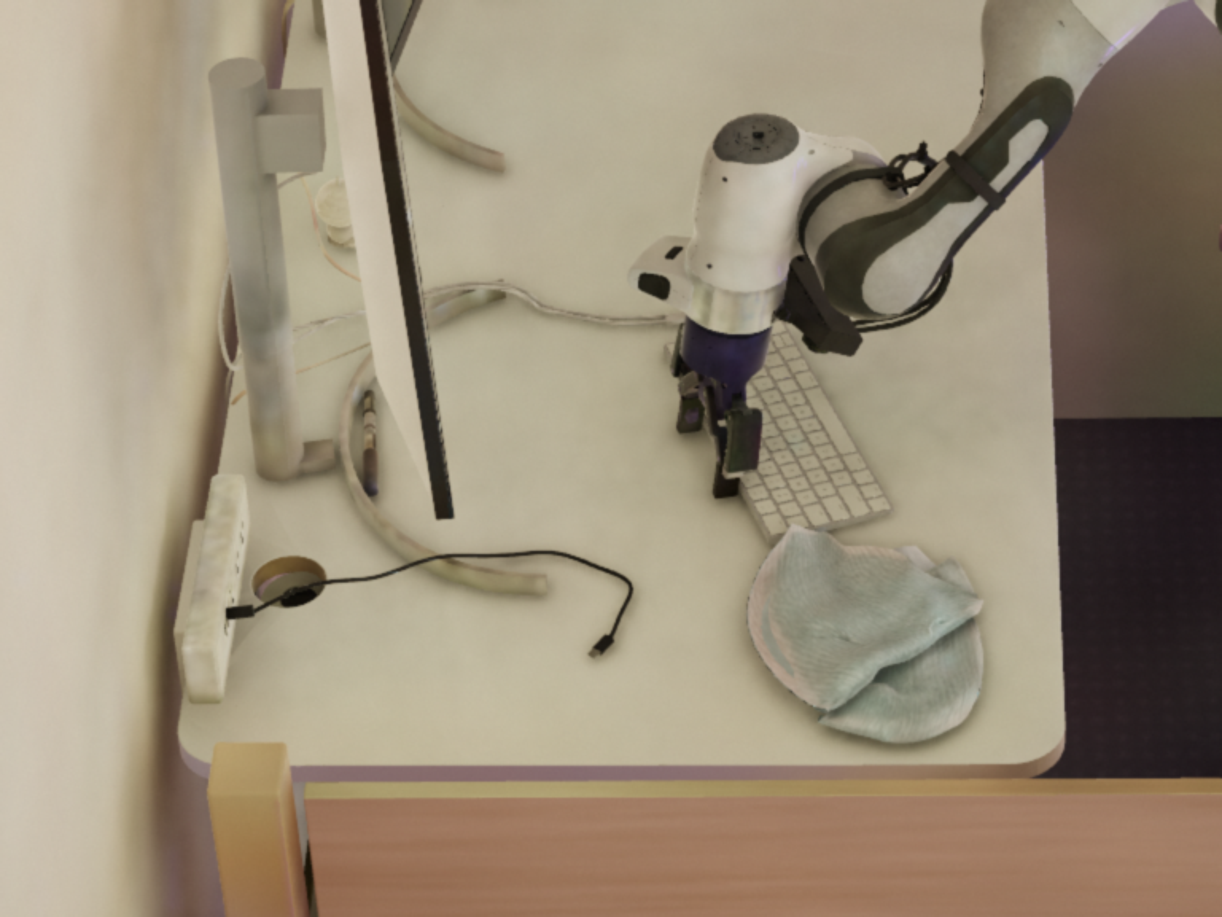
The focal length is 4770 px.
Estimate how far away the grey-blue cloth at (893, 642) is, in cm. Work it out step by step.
Actual size: about 20.1 cm
Edges: (746, 615), (983, 659)
Apparent size = sqrt((983 - 746)^2 + (659 - 615)^2) = 241 px
Distance = focal length * actual size / apparent size = 4770 * 20.1 / 241 = 397.8 cm
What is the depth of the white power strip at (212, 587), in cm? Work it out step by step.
Actual size: about 5.3 cm
Edges: (181, 583), (240, 592)
Apparent size = sqrt((240 - 181)^2 + (592 - 583)^2) = 60 px
Distance = focal length * actual size / apparent size = 4770 * 5.3 / 60 = 421.4 cm
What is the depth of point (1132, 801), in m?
3.764
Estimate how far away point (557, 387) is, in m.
4.251
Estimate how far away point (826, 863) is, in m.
3.824
